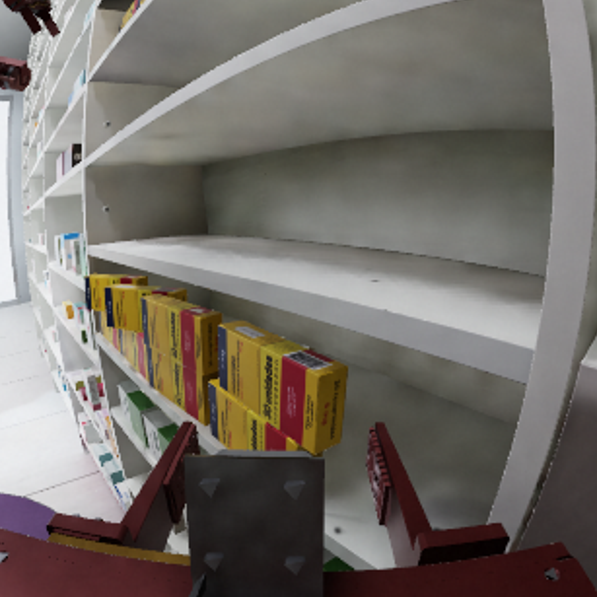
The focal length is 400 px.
How long would a straight line from pixel (504, 154) to pixel (292, 148) be? Use metres. Use a full sentence. Answer: Measured in 3D, the distance from pixel (504, 154) to pixel (292, 148) is 0.288 meters.
How long would a straight line from pixel (526, 67) to pixel (384, 294) be? Use metres. Use a full sentence. Answer: Measured in 3D, the distance from pixel (526, 67) to pixel (384, 294) is 0.151 meters.
How long would a straight line from pixel (358, 45) to pixel (352, 502) be? Use metres. Use a full sentence. Answer: Measured in 3D, the distance from pixel (358, 45) to pixel (352, 502) is 0.280 meters.
Estimate the camera's range to pixel (384, 294). Use metres. Use a full sentence. Answer: The camera is separated from pixel (384, 294) by 0.200 meters.
Is the distance from the camera to pixel (352, 502) smaller than the distance from the camera to pixel (292, 148)? (Y/N) Answer: Y
Which is more close to camera, pixel (358, 45) or pixel (504, 154)? Use a full sentence. Answer: Pixel (358, 45) and pixel (504, 154) differ in depth, and the closer of them is pixel (358, 45).
Looking at this photo, what's the depth of pixel (526, 67)? Use metres. Use a full sentence. Answer: The z-distance from the camera to pixel (526, 67) is 0.166 meters.
Tell me the distance from the viewpoint to pixel (98, 526). Use metres. Use a full sentence. Answer: Along the camera's viewing axis, pixel (98, 526) is 0.090 meters out.
